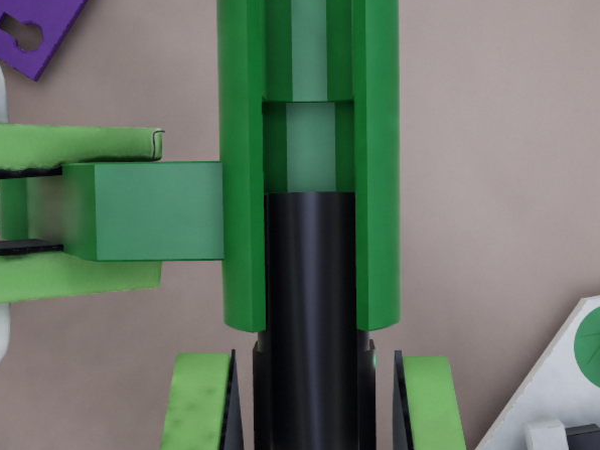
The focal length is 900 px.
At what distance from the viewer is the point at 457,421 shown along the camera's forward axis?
114 millimetres

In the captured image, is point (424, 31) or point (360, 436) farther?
point (424, 31)

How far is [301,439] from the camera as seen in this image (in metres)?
0.139

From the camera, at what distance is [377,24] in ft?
0.393

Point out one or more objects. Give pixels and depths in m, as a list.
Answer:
- lock plate (47, 9): 0.348 m

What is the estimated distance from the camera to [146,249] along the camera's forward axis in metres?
0.127

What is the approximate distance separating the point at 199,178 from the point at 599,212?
0.240 metres

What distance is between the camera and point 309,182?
13.9cm

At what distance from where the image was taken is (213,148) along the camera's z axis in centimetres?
34.5

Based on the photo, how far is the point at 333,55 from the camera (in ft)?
0.441

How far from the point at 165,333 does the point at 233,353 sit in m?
0.224

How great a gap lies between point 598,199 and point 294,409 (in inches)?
8.90

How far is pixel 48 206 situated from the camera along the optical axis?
0.151 metres

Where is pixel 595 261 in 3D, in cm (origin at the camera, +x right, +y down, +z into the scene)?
(10.9, 1.3, 33.1)

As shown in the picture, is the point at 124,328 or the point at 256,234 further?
the point at 124,328

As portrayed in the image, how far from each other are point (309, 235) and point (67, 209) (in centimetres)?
3.7

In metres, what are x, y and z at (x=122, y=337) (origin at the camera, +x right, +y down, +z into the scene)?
(-0.068, 0.043, 0.347)
